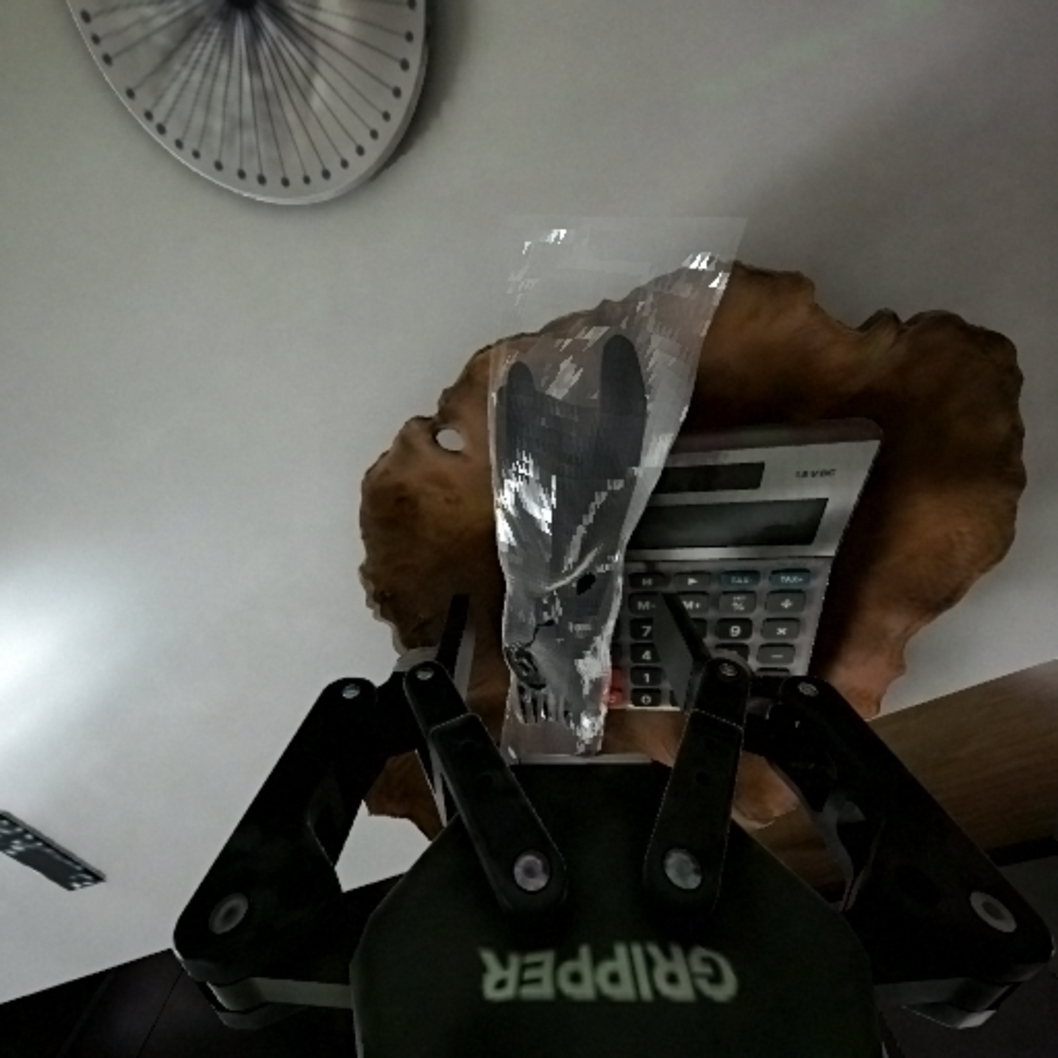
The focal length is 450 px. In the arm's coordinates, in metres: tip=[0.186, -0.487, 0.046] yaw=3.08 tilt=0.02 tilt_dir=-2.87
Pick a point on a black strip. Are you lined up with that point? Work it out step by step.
Black strip: at (36, 860)
Going straight down, the gripper lands at: (559, 582)
Gap right in the image: about -0.358 m
Gap up in the image: about -0.245 m
Image right, in the arm's axes = (cos(yaw), sin(yaw)) = (cos(3.08), sin(3.08)) = (-0.998, 0.062)
Image up, in the arm's axes = (-sin(yaw), cos(yaw)) = (-0.062, -0.998)
Move = gap right * image right + gap up * image up = -0.358 * (-0.998, 0.062) + (-0.245) * (-0.062, -0.998) = (0.372, 0.222) m
Goal = tip + move = (0.186, -0.487) + (0.372, 0.222) = (0.558, -0.265) m
Distance to move = sqrt(0.372^2 + 0.222^2) = 0.433 m
Lined up (within 0.02 m)? 0.433 >= 0.02, so no
